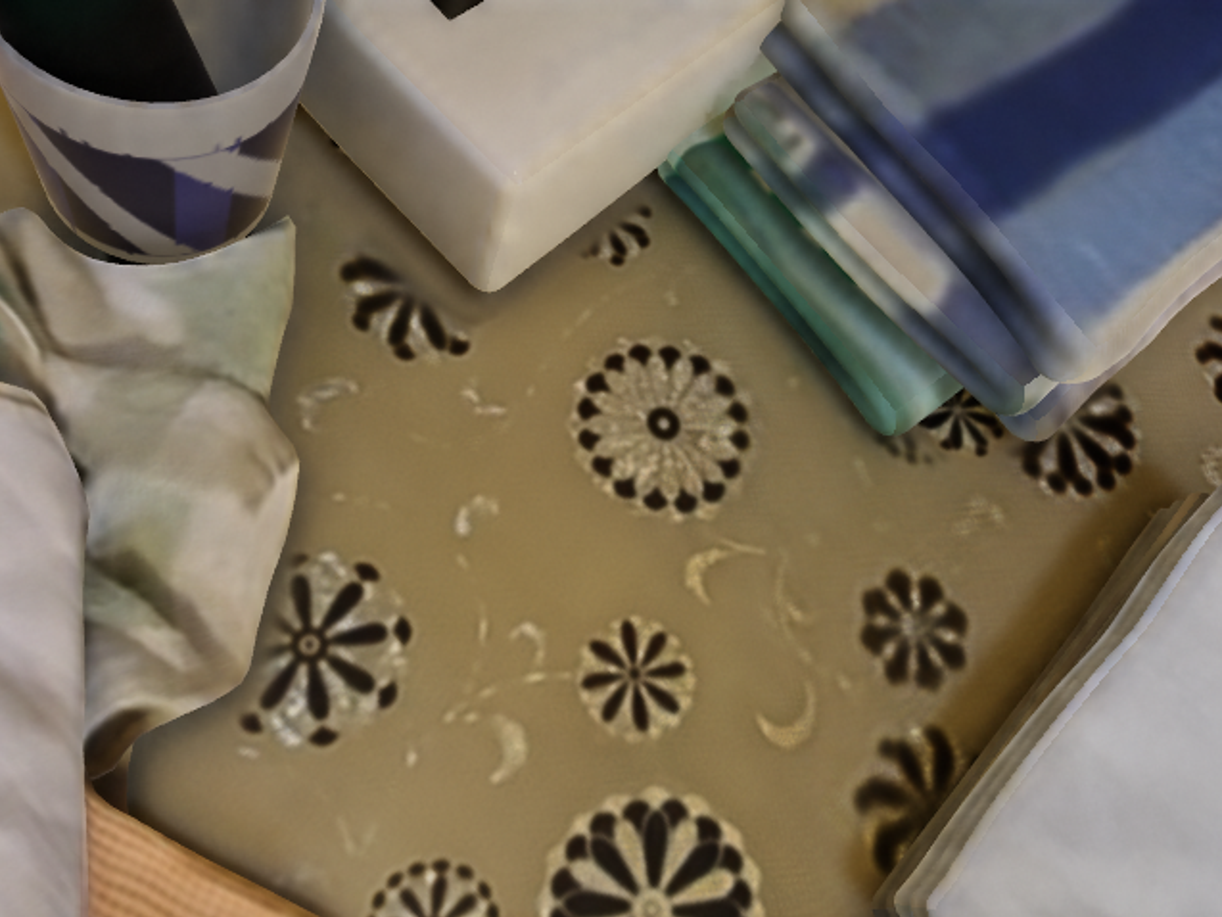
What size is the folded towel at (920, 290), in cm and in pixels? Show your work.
Real size ≈ 15.2 cm
Opposite edges: (739, 92), (1030, 410)
Size in the image = sqrt((1030 - 739)^2 + (410 - 92)^2) = 431 px
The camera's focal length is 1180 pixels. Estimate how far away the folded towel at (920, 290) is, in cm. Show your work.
Depth = focal length * real size / size in the image = 1180 * 15.2 / 431 = 41.6 cm
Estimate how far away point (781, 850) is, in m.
0.38
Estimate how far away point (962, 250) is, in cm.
40.8
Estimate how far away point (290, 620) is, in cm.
37.1
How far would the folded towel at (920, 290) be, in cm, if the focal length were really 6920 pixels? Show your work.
Depth = focal length * real size / size in the image = 6920 * 15.2 / 431 = 244.0 cm
